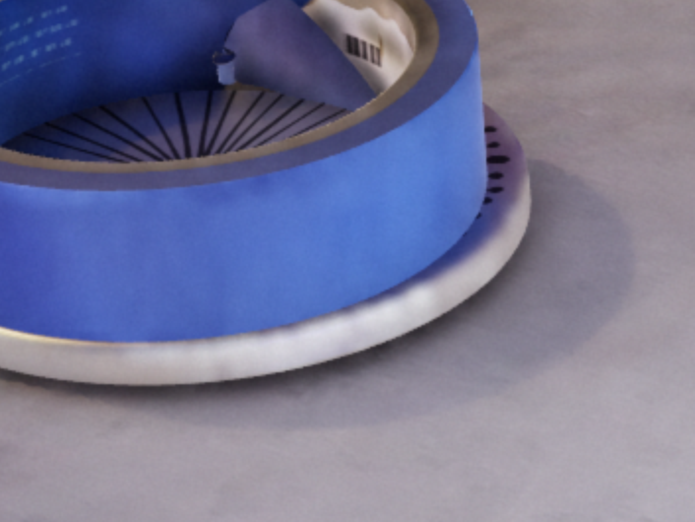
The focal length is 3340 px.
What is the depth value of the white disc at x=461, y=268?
19.5 inches
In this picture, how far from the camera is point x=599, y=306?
19.6 inches
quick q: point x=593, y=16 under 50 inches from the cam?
yes
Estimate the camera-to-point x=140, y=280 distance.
18.7 inches
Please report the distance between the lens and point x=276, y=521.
17.8 inches
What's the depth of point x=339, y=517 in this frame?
17.7 inches
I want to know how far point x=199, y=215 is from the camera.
18.5 inches
